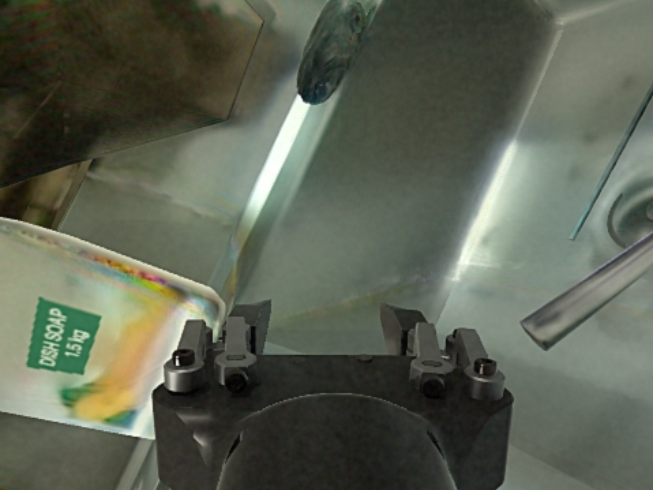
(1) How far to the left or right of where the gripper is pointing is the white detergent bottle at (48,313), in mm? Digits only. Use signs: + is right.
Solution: -217
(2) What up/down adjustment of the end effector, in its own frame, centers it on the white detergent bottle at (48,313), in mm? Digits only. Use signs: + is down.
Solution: 45
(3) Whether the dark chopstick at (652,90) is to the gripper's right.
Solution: yep
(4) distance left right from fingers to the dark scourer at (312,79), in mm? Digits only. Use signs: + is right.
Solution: -9
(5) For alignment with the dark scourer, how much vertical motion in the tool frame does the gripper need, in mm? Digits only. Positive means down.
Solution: -146
